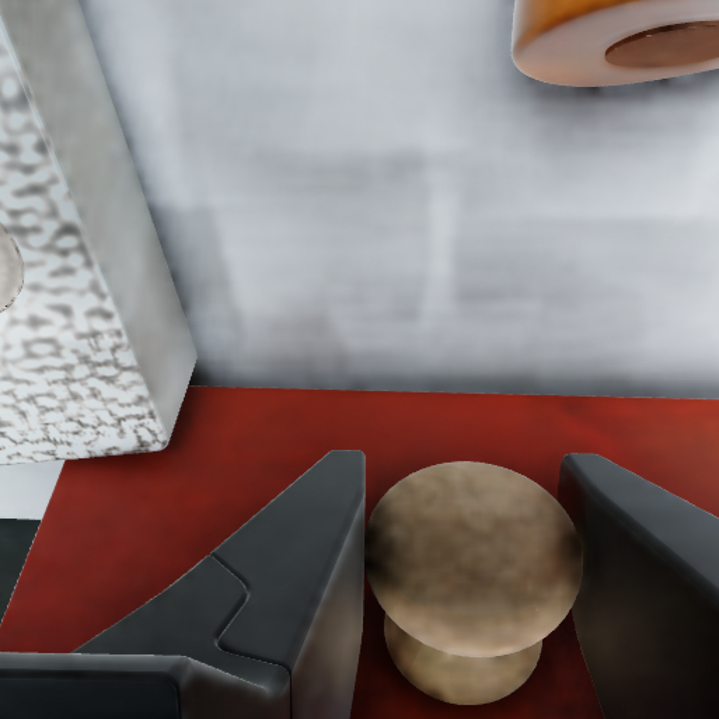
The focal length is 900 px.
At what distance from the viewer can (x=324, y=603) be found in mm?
70

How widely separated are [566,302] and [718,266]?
0.072 ft

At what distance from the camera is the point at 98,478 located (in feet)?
0.418

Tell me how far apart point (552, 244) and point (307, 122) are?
4.0 cm

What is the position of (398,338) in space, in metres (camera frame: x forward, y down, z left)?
(0.142, -0.003, -0.006)

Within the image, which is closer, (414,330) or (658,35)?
(658,35)

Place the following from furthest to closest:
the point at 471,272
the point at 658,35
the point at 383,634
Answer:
1. the point at 471,272
2. the point at 383,634
3. the point at 658,35

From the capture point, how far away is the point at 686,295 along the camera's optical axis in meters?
0.135

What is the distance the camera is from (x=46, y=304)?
112 mm

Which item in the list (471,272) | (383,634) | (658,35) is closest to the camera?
(658,35)

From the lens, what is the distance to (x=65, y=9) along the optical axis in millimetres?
103

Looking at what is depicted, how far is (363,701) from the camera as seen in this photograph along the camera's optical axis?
102 mm

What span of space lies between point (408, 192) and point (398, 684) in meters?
0.064

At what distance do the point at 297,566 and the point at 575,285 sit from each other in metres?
0.077

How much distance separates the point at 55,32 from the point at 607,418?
0.308ft

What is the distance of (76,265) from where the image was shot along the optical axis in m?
0.108

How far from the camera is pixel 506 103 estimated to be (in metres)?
0.116

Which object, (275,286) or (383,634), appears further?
(275,286)

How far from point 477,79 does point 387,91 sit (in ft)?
0.038

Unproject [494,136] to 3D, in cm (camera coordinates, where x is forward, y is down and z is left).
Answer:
(11.9, -3.0, -1.8)

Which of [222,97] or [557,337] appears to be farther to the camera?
[557,337]

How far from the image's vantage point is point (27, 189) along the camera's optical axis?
10.1cm

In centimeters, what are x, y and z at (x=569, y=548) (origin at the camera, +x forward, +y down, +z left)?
(9.4, 2.0, -2.2)
